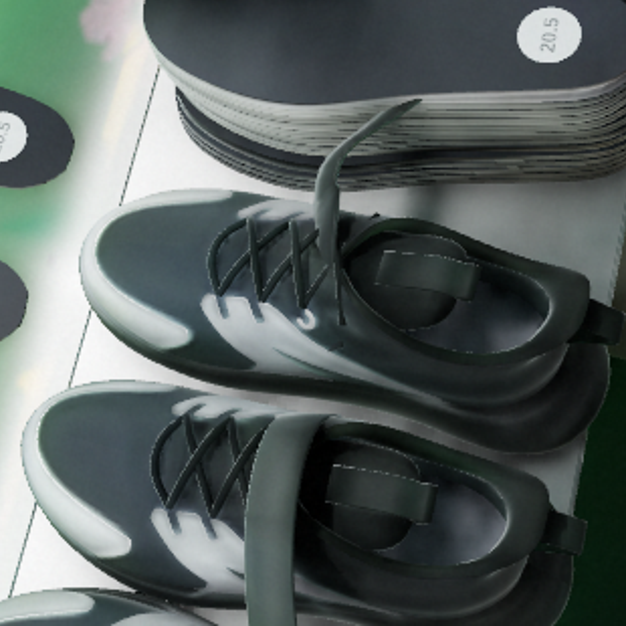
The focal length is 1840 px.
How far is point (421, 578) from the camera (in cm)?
74.1
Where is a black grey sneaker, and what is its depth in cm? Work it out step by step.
Location: (243, 307)
Opposite edges: (137, 199), (625, 315)
Apparent size = √((625 − 137)² + (315 − 199)²) = 502 px
Actual size ≈ 23.1 cm
Distance from the camera = focal length × actual size / apparent size = 1840 × 23.1 / 502 = 84.7 cm
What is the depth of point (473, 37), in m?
0.828
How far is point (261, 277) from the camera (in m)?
0.803
